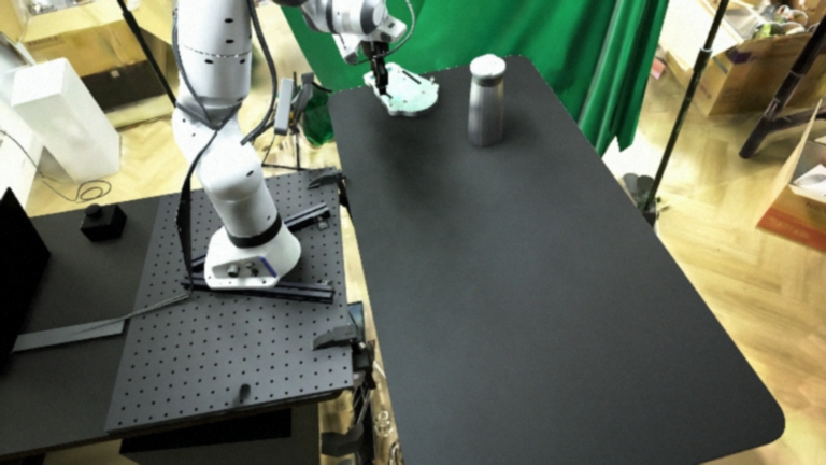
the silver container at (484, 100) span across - 9 cm
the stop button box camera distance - 127 cm
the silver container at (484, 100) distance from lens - 126 cm
